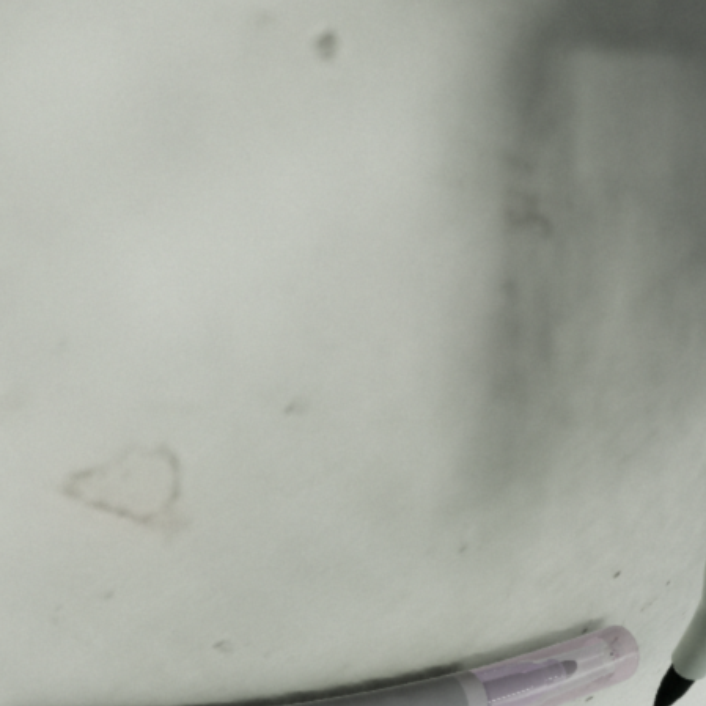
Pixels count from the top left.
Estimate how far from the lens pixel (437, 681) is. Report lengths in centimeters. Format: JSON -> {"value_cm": 7.8}
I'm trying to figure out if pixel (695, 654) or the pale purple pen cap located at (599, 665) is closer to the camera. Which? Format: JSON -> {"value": "pixel (695, 654)"}
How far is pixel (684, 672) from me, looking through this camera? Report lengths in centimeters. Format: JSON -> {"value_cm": 3.8}
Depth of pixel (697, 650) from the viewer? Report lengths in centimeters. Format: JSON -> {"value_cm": 3.6}
